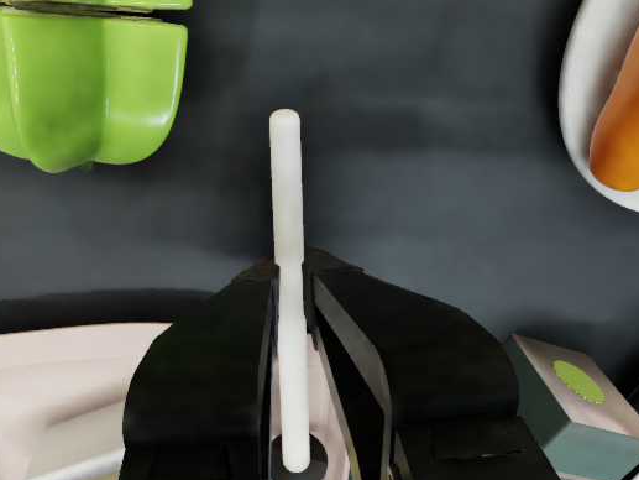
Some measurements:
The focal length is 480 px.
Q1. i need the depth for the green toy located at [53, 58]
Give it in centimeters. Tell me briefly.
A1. I'd estimate 7.3 centimeters.

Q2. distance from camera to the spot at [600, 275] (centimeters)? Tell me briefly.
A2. Close to 17.7 centimeters.

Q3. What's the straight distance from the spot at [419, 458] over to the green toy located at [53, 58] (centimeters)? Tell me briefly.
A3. ~8.3 centimeters

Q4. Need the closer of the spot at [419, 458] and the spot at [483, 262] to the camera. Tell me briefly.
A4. The spot at [419, 458] is in front.

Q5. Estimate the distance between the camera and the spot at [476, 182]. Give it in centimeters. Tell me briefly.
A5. Close to 14.9 centimeters.

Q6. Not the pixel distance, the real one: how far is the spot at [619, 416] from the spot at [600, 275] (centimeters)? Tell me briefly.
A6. Roughly 4.5 centimeters.

